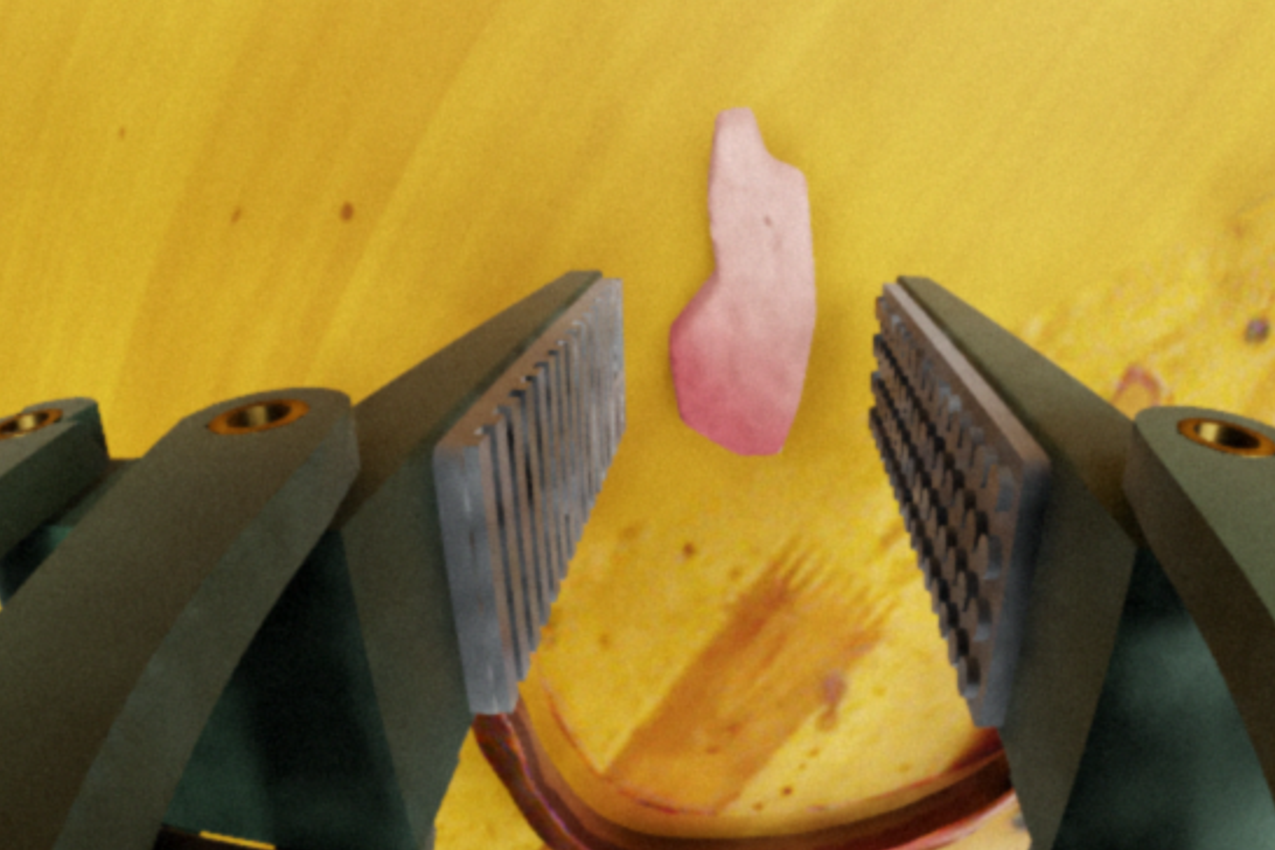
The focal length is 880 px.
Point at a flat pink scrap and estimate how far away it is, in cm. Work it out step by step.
Position in the image: (764, 258)
Endpoints: (719, 444), (776, 159)
Apparent span = √((776 - 719)² + (444 - 159)²) = 291 px
True span ≈ 5.0 cm
Depth = focal length · true span / apparent span = 880 · 5.0 / 291 = 15.1 cm
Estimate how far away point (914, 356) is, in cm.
8.6
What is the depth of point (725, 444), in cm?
15.5
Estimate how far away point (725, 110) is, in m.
0.134
